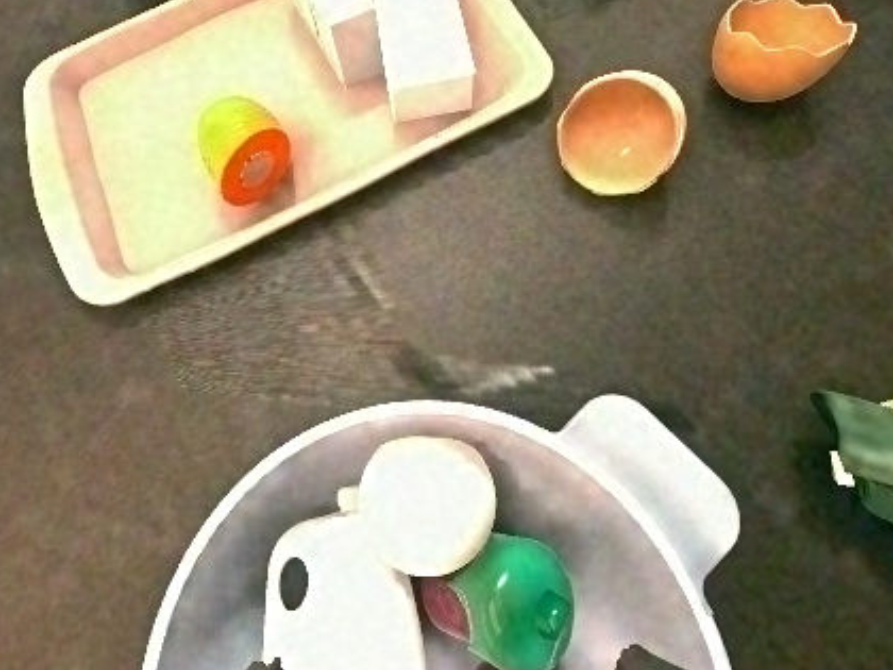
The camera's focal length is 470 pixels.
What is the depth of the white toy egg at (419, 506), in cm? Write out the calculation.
True size: about 3.5 cm
Edge pixels: (359, 506), (494, 506)
Size in the image = 494 - 359 = 135 px
Distance from the camera = focal length * true size / size in the image = 470 * 3.5 / 135 = 12.2 cm
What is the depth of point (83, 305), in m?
0.197
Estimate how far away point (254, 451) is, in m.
0.169
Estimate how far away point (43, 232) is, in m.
0.213
